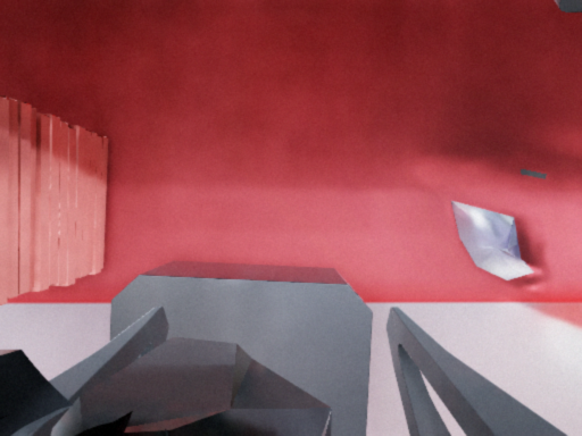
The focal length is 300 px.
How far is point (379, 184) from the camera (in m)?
0.937
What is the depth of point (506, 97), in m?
0.934
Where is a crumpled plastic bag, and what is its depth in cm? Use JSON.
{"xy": [483, 243], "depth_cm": 91.6}
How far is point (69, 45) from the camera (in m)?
0.924
